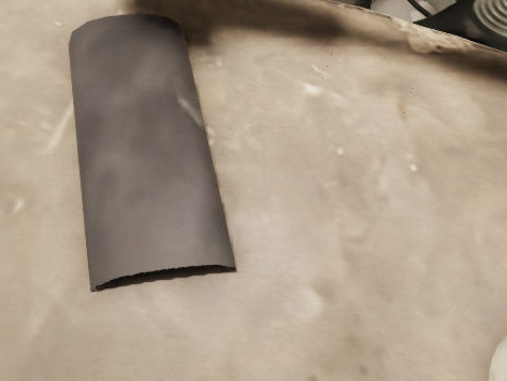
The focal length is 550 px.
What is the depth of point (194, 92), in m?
0.227
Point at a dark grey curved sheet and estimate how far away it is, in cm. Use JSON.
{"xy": [160, 214], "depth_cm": 19.1}
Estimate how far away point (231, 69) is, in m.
0.247
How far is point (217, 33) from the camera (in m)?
0.257
